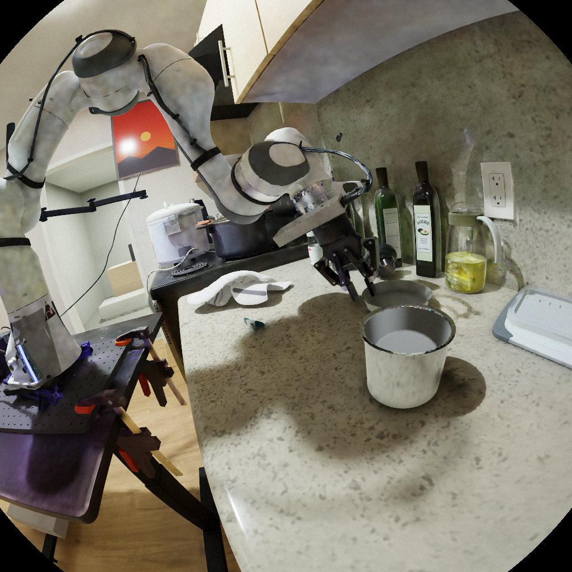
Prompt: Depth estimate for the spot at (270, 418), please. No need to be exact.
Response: ~25 cm

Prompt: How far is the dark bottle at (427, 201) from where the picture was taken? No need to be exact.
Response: ~46 cm

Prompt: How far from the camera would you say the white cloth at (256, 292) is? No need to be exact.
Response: ~55 cm

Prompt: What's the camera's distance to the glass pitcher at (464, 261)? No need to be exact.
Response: ~39 cm

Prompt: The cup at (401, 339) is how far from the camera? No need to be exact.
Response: ~28 cm

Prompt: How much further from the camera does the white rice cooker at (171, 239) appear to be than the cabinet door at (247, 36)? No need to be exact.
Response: ~53 cm

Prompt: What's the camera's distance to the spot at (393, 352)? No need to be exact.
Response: ~20 cm

